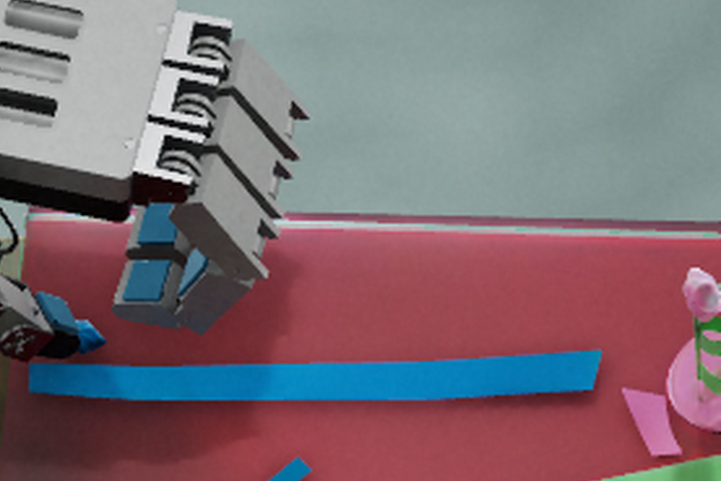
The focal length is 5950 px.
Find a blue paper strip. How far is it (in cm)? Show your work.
Position in the image: (308, 380)
Edges: (29, 387), (595, 373)
Span in the image = √((595 - 29)² + (387 - 373)²) = 566 px
Actual span ≈ 25.9 cm
Depth = focal length × actual span / span in the image = 5950 × 25.9 / 566 = 272.3 cm
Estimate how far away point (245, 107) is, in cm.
266.5
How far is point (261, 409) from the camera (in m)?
2.73
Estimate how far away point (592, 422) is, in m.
2.70
